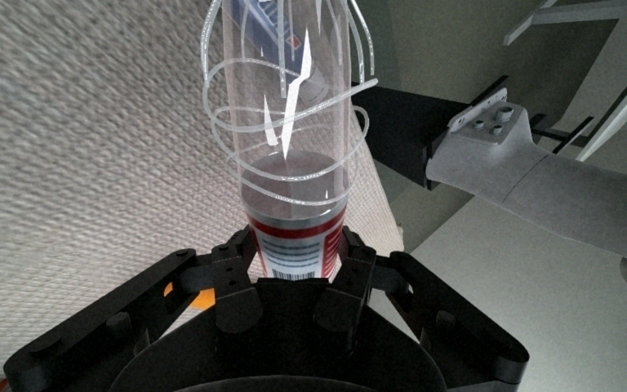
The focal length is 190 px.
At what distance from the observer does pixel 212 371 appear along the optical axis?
0.151 ft

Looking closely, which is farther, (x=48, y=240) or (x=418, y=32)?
(x=418, y=32)

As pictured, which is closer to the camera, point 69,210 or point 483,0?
point 69,210

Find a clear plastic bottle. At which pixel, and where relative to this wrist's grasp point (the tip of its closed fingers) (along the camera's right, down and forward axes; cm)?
(305, 145), offset (0.9, -5.0, -8.3)

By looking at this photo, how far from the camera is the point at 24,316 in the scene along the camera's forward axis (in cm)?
19.6

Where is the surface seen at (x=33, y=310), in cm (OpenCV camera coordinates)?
(-29.4, 12.0, 19.7)

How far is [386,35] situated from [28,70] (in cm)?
124.5

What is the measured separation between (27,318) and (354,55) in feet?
4.00

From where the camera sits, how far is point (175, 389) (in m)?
0.04

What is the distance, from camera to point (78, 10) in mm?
116

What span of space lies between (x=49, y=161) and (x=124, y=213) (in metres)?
0.06

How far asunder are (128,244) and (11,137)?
0.12 m

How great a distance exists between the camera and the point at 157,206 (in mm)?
199

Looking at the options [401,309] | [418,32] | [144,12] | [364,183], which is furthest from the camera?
[418,32]

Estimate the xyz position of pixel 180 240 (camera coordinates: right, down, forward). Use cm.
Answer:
(-16.5, 5.5, 23.4)

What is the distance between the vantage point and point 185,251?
0.313 ft

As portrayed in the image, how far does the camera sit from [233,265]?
0.260 ft

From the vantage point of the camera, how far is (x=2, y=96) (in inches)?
4.71
